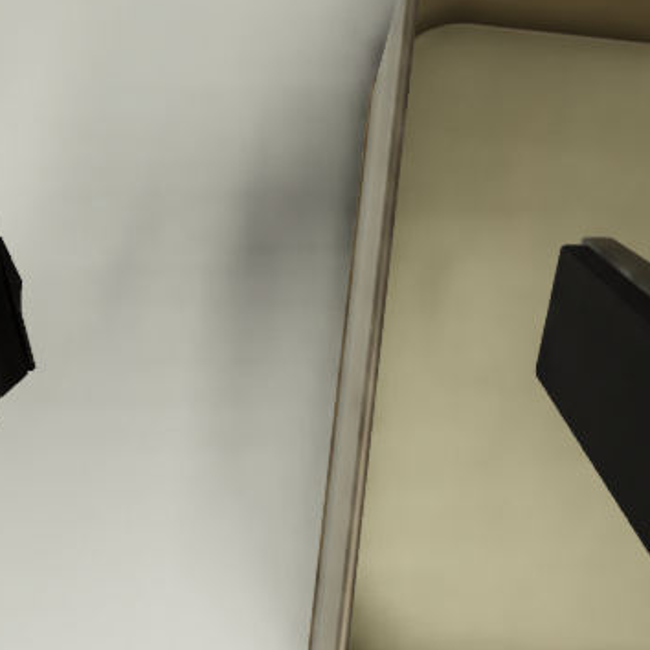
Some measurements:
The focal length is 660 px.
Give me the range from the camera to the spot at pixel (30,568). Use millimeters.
Approximately 164 millimeters
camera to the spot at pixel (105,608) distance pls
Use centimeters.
Approximately 16.4 centimeters
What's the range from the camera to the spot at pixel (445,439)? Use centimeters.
Approximately 16.6 centimeters
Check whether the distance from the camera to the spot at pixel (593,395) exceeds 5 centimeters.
Yes
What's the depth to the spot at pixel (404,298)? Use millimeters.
Approximately 168 millimeters
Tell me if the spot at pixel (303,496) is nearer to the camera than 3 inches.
No
